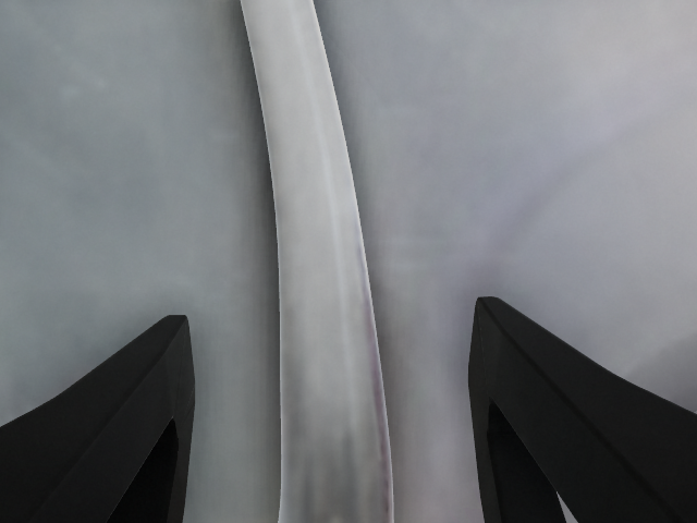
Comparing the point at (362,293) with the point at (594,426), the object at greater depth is the point at (362,293).
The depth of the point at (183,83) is 5 inches.
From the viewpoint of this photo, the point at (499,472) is 4 inches away.
